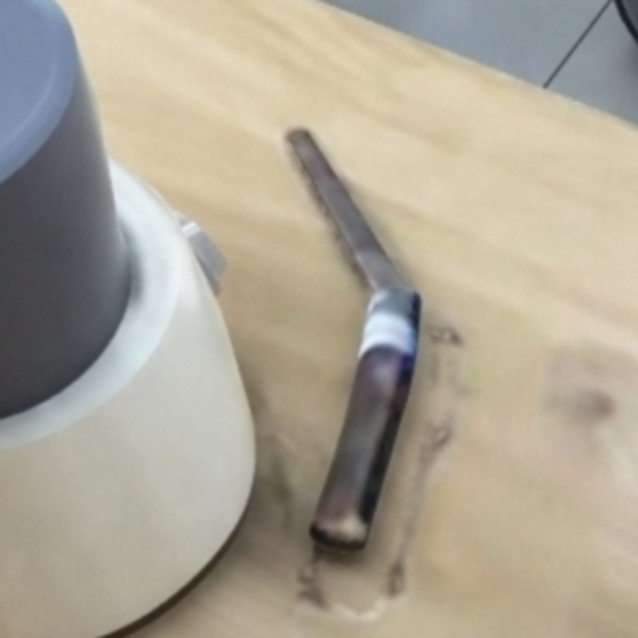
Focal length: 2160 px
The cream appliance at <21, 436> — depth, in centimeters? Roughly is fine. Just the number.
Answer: 57
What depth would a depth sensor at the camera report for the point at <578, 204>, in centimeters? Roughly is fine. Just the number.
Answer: 69
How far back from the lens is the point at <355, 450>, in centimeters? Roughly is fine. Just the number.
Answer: 64
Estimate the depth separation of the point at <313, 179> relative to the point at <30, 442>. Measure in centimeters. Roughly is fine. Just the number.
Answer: 14
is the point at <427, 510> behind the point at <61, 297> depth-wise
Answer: Yes.
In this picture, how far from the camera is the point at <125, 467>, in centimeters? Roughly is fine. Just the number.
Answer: 59
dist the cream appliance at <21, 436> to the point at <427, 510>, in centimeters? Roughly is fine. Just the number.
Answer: 13
